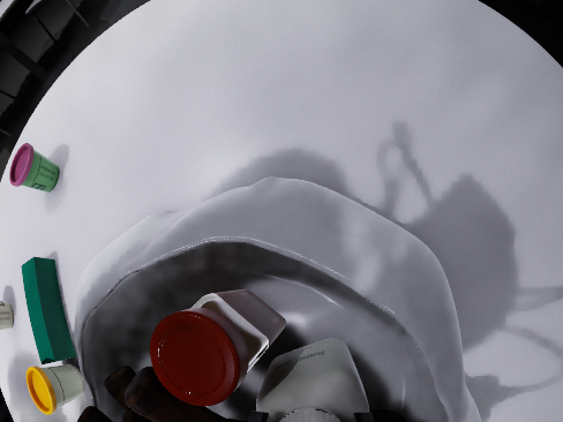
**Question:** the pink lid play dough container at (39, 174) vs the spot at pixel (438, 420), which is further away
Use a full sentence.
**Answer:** Of the pink lid play dough container at (39, 174) and the spot at pixel (438, 420), the more distant from the viewpoint is the pink lid play dough container at (39, 174).

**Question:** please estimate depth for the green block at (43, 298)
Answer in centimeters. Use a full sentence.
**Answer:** From the viewpoint of this photo, the green block at (43, 298) is 21.8 cm away.

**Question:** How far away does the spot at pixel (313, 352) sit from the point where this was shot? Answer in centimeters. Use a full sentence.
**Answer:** The distance from the camera to the spot at pixel (313, 352) comes out to 15.4 cm.

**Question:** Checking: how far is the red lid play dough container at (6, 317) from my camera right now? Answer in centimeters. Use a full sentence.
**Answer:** The red lid play dough container at (6, 317) is at a depth of 23.8 cm.

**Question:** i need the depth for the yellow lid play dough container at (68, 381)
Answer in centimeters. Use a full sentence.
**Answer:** The picture puts the yellow lid play dough container at (68, 381) at a depth of 19.9 cm.

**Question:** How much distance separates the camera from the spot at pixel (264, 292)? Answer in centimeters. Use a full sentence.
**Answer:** From where the picture was taken, the spot at pixel (264, 292) is about 20.5 cm away.

